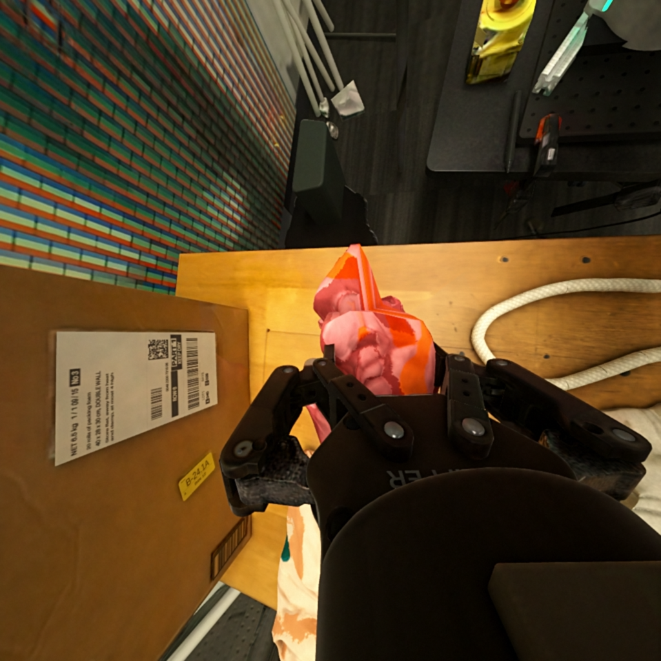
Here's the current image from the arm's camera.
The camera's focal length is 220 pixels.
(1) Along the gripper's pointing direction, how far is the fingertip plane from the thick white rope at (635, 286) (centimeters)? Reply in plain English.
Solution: Counting only the direction the gripper points, the thick white rope at (635, 286) is ahead of the jaw tips by 8.1 cm.
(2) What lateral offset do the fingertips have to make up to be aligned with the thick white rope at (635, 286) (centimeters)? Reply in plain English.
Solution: The lateral offset of the thick white rope at (635, 286) from the gripper fingertips is 28.7 cm right.
